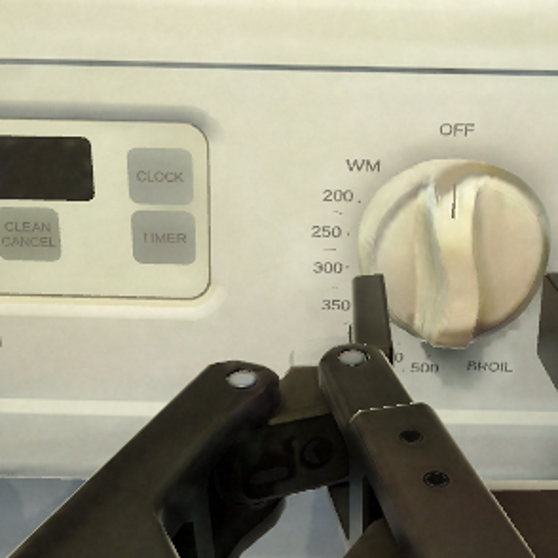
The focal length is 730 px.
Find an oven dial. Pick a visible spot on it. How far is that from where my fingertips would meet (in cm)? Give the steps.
Where the fingertips would meet: at (460, 308), depth ≈ 17.0 cm
Oven dial: at (481, 274), depth ≈ 20.5 cm
Ahead = object depth - fingertip depth = 20.5 - 17.0 = 3.5 cm
Right of the fingertips ≈ 1.2 cm
Down from the fingertips ≈ -0.9 cm
Total distance = sqrt(ahead^2 + right^2 + down^2) = sqrt(3.5^2 + 1.2^2 + (-0.9)^2) = 3.8 cm
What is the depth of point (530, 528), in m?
0.089
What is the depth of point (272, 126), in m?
0.201
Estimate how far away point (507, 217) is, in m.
0.200
